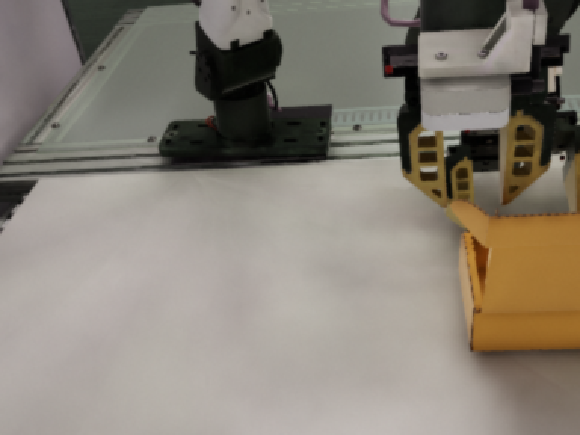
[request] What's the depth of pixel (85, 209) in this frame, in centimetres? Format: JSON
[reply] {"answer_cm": 80.1}
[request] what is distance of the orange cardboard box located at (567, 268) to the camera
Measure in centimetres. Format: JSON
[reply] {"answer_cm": 46.3}
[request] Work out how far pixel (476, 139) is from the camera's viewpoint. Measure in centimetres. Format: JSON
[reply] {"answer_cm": 66.5}
